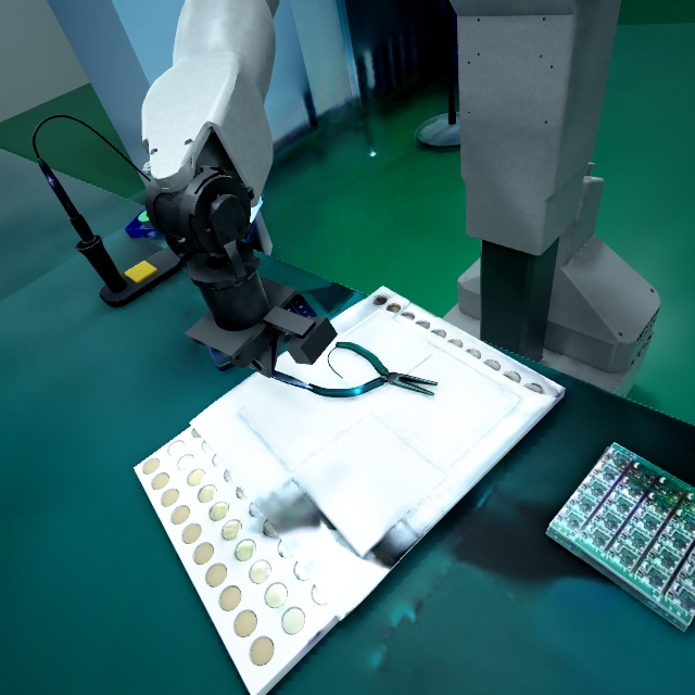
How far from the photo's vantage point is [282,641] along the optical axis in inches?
15.92

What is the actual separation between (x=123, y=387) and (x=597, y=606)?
0.634m

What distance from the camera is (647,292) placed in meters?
1.165

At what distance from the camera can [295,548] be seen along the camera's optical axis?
45.6 centimetres

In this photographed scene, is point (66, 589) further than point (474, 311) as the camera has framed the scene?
No

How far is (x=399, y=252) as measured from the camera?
2.123 metres

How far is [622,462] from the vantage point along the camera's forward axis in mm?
454

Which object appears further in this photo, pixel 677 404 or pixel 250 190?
pixel 677 404

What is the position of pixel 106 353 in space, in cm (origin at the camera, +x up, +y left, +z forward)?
(-1.0, 38.4, 75.3)

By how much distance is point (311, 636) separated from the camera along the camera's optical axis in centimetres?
40.2

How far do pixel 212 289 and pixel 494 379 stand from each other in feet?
1.088

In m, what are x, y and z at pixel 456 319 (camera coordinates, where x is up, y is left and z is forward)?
(0.083, -0.325, 1.405)

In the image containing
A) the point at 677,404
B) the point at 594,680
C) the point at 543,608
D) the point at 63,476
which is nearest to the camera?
the point at 594,680

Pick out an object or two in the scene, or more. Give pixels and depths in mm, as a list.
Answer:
- white board [213,522]: 494 mm
- black soldering iron [81,226]: 760 mm
- soldering iron stand [133,282]: 858 mm
- green circuit board panel [627,488]: 437 mm
- green pliers [369,386]: 568 mm

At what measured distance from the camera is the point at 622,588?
392mm

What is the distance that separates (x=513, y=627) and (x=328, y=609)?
15.6 centimetres

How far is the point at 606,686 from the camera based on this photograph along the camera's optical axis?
0.355 metres

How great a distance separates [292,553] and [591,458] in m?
0.314
